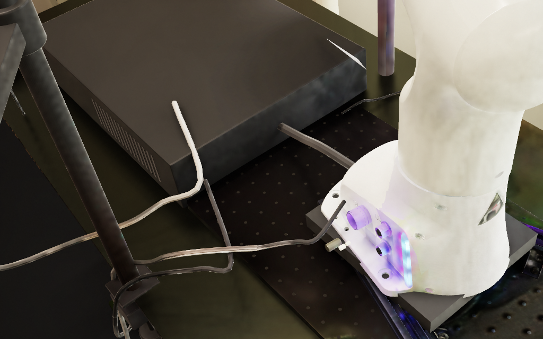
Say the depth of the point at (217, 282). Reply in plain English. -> Looking through the camera, the point at (217, 282) is about 32.3in away.
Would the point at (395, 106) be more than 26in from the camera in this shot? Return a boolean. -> True
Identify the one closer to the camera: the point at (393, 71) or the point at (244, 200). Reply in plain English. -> Between the point at (393, 71) and the point at (244, 200), the lens is nearest to the point at (244, 200).
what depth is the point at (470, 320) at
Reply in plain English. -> The photo places the point at (470, 320) at a depth of 28.7in.
